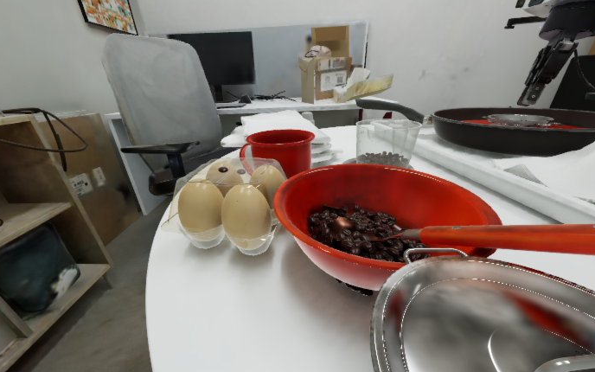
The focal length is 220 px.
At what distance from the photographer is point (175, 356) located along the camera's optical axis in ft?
0.416

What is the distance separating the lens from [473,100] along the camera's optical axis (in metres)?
2.084

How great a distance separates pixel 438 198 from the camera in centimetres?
21.2

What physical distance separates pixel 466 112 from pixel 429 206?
58.0 centimetres

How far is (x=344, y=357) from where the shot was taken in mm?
128

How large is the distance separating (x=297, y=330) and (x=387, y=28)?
2.284 m

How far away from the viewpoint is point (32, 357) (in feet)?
2.440

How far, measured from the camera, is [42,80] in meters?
1.056

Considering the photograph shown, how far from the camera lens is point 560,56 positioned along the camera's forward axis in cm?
44.1

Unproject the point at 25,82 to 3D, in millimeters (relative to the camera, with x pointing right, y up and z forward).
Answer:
(-1259, 474, 984)

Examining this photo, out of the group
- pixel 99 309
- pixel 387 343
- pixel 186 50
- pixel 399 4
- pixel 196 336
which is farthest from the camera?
pixel 399 4

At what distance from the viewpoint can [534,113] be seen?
58.7 cm

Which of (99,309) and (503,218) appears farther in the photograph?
(99,309)

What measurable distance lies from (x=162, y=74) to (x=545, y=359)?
1381mm

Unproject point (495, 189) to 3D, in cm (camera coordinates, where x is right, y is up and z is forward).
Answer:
(26.2, -0.7, 31.3)

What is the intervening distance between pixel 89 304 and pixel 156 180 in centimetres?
63.3

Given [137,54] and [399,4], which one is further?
[399,4]
